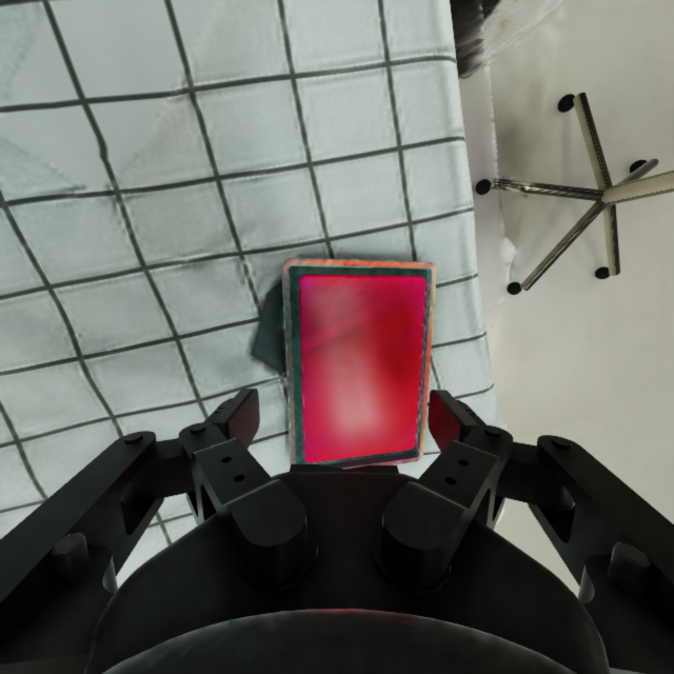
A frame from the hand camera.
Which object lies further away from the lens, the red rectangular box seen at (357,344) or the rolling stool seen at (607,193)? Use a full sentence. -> Between the red rectangular box seen at (357,344) and the rolling stool seen at (607,193), the more distant from the lens is the rolling stool.
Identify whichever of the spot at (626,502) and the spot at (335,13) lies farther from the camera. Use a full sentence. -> Between the spot at (626,502) and the spot at (335,13), the more distant from the lens is the spot at (335,13).
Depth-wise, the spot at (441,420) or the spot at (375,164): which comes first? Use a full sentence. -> Between the spot at (441,420) and the spot at (375,164), the lens is nearest to the spot at (441,420).
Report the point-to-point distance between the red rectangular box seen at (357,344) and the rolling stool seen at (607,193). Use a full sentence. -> The 3D distance between the red rectangular box seen at (357,344) and the rolling stool seen at (607,193) comes to 102.1 centimetres.
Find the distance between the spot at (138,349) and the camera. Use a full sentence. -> Measured from the camera, the spot at (138,349) is 15.6 centimetres away.
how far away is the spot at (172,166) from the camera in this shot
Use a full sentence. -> The z-distance from the camera to the spot at (172,166) is 14.0 centimetres.
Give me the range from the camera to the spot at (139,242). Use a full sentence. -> Measured from the camera, the spot at (139,242) is 14.1 centimetres away.
